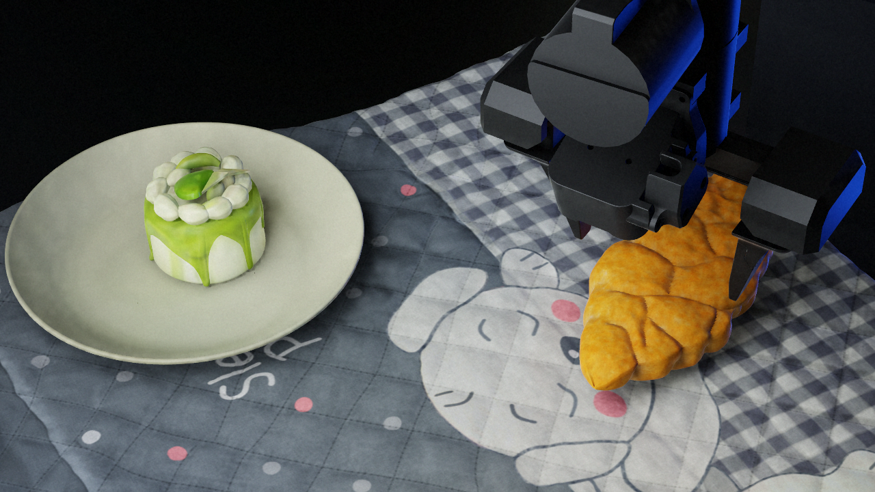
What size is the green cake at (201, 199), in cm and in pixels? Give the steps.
Actual size ≈ 7.3 cm
Endpoints: (195, 152), (213, 283)
Size in the image = √((213 − 195)² + (283 − 152)²) = 132 px
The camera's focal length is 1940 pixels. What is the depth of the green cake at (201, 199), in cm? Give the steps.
Depth = focal length × actual size / size in the image = 1940 × 7.3 / 132 = 107.3 cm
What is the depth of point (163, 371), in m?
1.034
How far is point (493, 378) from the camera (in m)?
1.027
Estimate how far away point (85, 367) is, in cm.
103.7
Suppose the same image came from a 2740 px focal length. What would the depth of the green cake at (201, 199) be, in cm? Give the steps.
Depth = focal length × actual size / size in the image = 2740 × 7.3 / 132 = 151.5 cm
